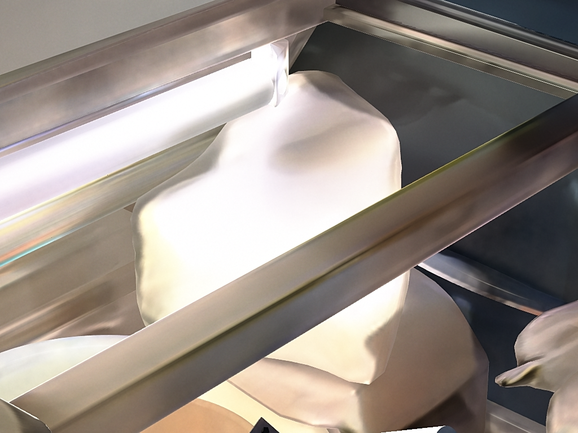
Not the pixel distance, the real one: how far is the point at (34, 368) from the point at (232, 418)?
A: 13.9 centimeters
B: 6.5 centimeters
A: 13.9 centimeters
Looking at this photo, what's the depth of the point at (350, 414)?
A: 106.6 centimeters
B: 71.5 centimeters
A: 106.6 centimeters
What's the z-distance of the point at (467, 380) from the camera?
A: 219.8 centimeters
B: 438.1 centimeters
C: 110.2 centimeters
C: 110.2 centimeters
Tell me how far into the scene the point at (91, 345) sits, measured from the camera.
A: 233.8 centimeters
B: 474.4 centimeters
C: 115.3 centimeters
C: 115.3 centimeters
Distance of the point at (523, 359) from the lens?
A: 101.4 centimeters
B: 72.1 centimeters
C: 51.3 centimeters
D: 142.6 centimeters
A: 101.4 centimeters
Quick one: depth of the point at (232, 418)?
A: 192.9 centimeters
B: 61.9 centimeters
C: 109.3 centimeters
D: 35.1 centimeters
C: 109.3 centimeters
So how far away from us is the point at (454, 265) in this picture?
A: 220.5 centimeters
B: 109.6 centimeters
B: 109.6 centimeters
